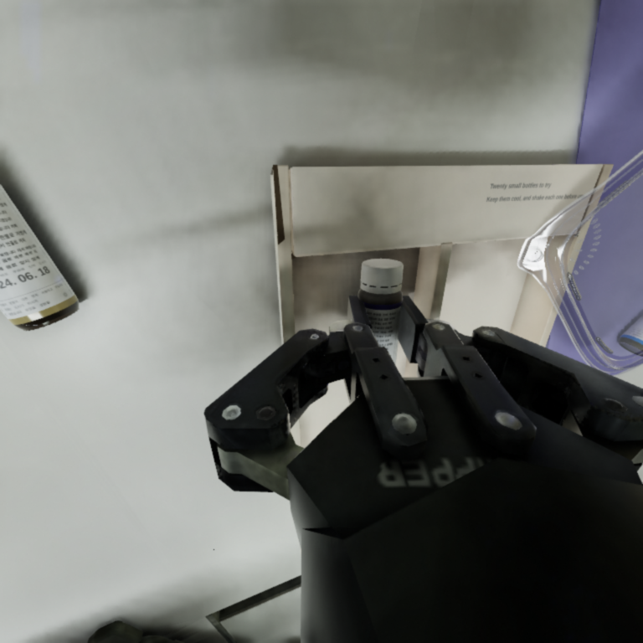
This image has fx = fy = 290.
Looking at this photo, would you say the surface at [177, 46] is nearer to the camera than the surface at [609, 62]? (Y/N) Y
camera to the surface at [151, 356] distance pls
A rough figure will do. Around 16 cm.
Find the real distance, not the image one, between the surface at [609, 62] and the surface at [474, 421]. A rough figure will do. Straight line: 22 cm.
